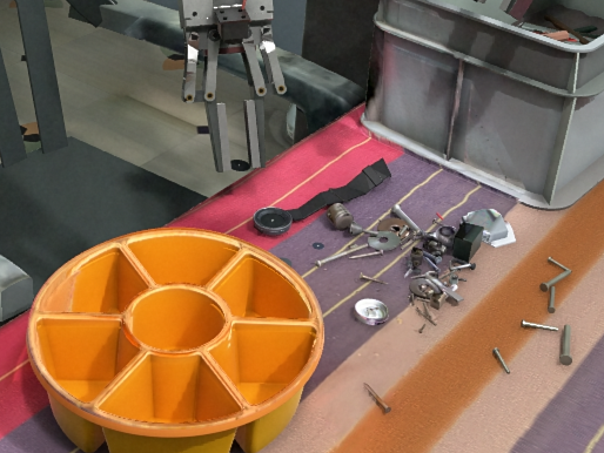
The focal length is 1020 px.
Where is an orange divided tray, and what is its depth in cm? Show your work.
Location: (174, 310)
Edges: (50, 405), (311, 289)
Apparent size = sqrt((311 - 50)**2 + (405 - 289)**2) = 286 px
Physical size ~ 20.8 cm
Depth = focal length * physical size / apparent size = 1020 * 20.8 / 286 = 74.2 cm
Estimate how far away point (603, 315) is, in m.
0.84
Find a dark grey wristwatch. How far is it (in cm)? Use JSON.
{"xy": [264, 220], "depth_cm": 92.0}
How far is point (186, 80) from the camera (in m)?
0.91
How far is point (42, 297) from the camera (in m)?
0.73
